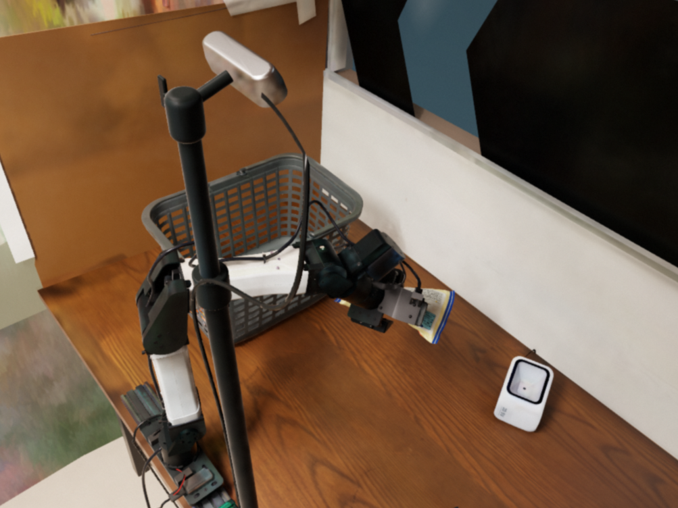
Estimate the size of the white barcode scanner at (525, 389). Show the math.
Real size: about 14.1 cm
Endpoints: (513, 426), (535, 361)
Size in pixels = sqrt((535 - 513)^2 + (426 - 361)^2) = 69 px
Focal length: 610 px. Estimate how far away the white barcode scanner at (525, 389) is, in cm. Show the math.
Depth = focal length * real size / size in pixels = 610 * 14.1 / 69 = 124.7 cm
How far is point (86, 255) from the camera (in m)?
1.507
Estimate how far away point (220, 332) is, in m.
0.583
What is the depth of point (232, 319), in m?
1.286
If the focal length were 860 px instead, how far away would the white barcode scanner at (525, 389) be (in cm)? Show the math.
Depth = focal length * real size / size in pixels = 860 * 14.1 / 69 = 175.7 cm
